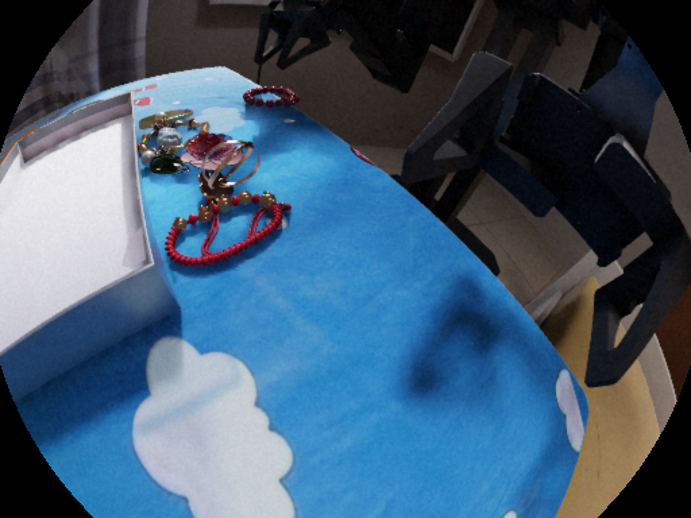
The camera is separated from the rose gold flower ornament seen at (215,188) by 137 millimeters.
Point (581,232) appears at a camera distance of 103 millimeters.
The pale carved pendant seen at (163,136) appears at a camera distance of 150 millimeters.
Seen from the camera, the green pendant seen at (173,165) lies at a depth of 139 millimeters.
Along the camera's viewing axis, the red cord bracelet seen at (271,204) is 143 millimeters out.
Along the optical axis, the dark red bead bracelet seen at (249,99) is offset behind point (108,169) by 120 millimeters.
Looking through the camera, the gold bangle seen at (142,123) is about 156 millimeters away.
